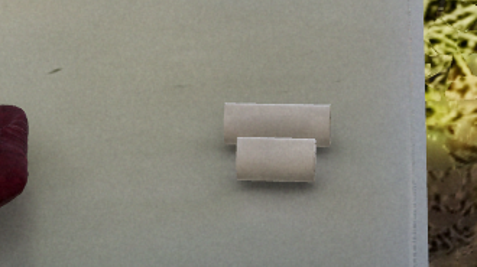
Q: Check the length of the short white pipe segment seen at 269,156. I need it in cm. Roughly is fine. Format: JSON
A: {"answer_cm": 3}
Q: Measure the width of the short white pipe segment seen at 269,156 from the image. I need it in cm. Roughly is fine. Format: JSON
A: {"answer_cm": 2}
